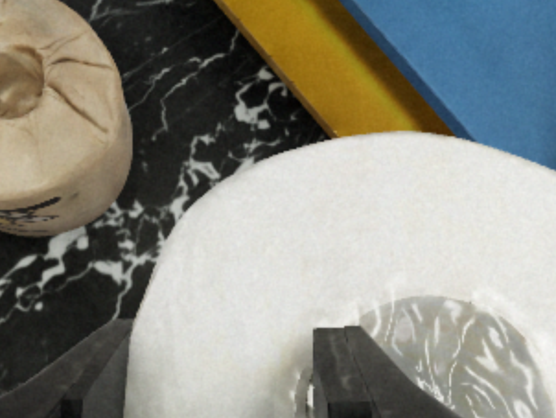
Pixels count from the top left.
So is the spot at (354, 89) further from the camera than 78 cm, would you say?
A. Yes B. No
B
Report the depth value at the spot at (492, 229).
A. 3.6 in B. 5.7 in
B
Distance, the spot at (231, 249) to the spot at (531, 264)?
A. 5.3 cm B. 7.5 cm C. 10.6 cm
A
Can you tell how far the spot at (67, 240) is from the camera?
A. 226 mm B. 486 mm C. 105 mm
B
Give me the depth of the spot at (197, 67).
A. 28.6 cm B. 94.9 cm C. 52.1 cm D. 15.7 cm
C
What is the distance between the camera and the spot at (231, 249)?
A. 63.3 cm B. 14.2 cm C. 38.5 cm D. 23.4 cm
B
